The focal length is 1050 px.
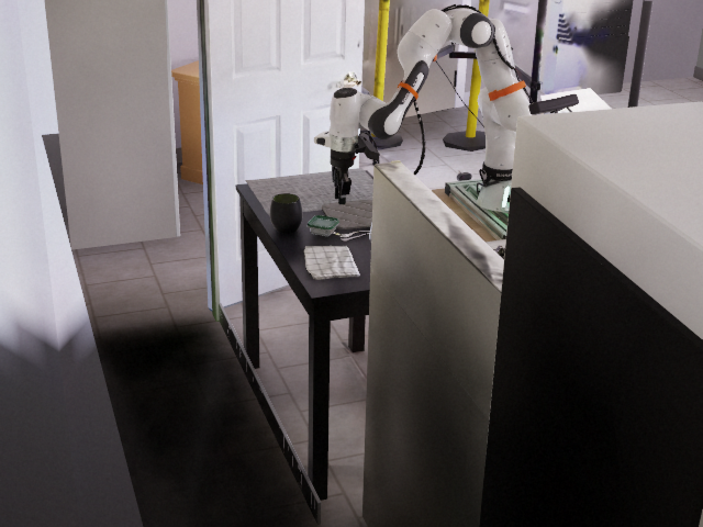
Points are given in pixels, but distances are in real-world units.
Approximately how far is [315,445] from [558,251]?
1656 millimetres

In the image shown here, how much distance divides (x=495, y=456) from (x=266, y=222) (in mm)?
1553

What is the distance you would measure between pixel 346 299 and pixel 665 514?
5.294 feet

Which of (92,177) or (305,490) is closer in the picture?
(305,490)

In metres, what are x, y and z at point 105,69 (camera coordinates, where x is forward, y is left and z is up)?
(4.623, 1.082, 0.855)

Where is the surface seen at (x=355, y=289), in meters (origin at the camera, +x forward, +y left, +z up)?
(3.027, -0.011, -0.075)

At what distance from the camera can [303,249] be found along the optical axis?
128.27 inches

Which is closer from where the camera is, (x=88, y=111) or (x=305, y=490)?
(x=305, y=490)

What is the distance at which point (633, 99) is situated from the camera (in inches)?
123.69

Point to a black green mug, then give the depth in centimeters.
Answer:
[289,210], 331.0 centimeters

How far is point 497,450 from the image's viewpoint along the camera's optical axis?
6.834 feet

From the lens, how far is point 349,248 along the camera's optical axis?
3.272 m

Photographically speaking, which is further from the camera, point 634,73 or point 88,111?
point 88,111

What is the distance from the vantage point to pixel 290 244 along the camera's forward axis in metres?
3.292

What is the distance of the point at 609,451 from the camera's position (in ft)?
5.409

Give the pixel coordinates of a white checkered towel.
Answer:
(335, 266)

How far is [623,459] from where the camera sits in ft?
5.277

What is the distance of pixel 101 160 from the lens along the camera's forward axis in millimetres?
4792

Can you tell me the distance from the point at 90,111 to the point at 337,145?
194.8cm
